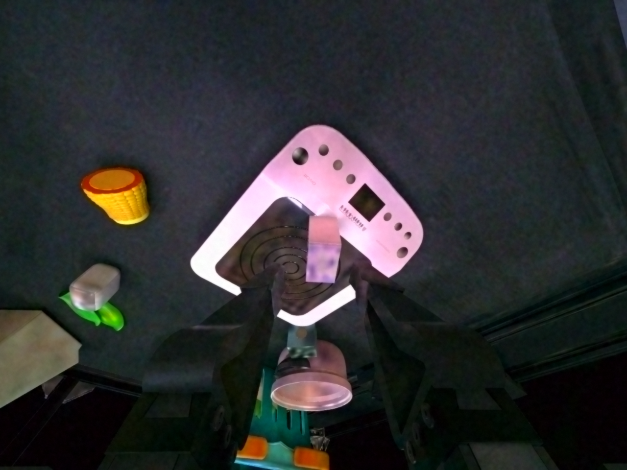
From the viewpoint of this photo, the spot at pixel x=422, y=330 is 6 centimeters away.
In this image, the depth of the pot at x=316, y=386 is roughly 37 centimeters.
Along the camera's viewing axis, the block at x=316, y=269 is 15 centimeters out.
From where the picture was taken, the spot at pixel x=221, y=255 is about 20 centimeters away.
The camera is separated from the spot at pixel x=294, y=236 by 18 centimeters.
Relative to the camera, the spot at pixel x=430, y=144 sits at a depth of 17 centimeters.
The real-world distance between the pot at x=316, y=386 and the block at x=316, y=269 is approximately 32 centimeters.
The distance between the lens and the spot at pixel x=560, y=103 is 16 centimeters.
